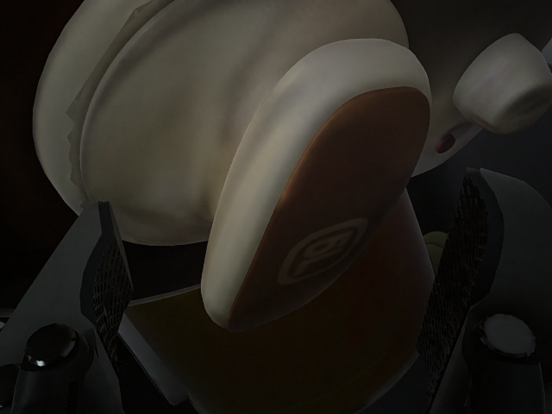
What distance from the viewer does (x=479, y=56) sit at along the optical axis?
0.538 feet

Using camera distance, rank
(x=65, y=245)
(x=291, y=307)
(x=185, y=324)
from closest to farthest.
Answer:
(x=65, y=245) < (x=291, y=307) < (x=185, y=324)

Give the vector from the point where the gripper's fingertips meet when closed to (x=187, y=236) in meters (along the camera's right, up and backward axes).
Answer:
(-0.029, -0.010, -0.026)

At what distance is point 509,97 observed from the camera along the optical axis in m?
0.159

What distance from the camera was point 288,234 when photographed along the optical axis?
106 mm

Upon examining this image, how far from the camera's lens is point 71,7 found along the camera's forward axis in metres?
0.100

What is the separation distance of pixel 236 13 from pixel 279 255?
5.1 cm

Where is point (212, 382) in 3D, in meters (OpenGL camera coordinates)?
(-0.048, -0.134, -0.396)

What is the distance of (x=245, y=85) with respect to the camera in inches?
4.43

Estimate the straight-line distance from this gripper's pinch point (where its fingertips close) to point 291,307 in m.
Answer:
0.034

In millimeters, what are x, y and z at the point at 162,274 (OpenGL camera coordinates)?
(-44, -26, -203)

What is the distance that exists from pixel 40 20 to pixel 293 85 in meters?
0.051

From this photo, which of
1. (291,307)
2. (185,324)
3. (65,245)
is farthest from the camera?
(185,324)

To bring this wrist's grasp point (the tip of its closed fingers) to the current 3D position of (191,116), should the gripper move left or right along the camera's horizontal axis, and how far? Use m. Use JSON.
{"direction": "left", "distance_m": 0.021}

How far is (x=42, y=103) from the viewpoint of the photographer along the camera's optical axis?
0.110 m

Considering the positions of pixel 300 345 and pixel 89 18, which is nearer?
pixel 89 18

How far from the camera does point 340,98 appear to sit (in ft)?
0.290

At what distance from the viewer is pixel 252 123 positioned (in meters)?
0.096

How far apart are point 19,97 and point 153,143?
0.095ft

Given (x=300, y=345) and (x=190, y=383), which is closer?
(x=300, y=345)

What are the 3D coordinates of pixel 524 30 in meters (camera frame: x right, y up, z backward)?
(0.081, 0.058, -0.170)

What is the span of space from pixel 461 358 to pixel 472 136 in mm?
155

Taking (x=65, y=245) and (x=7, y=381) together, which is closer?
(x=7, y=381)

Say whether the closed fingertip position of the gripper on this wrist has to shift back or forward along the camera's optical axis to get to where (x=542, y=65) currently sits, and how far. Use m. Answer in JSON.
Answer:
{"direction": "forward", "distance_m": 0.027}

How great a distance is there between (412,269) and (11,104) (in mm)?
356

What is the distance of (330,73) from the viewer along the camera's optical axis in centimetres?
8.8

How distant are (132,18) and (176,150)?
0.105 ft
